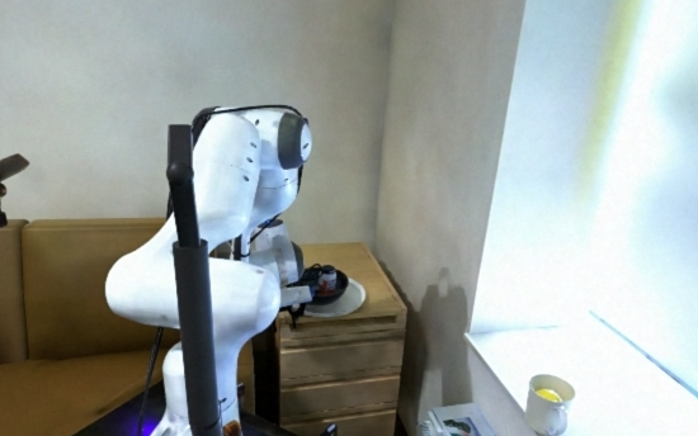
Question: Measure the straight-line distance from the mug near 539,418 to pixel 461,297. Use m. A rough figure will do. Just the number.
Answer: 0.5

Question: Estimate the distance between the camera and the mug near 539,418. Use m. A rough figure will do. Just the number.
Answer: 1.0

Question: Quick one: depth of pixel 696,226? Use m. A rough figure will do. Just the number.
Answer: 1.1

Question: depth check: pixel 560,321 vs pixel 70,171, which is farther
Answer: pixel 70,171

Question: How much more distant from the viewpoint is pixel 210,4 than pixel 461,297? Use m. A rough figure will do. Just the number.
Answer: 0.4

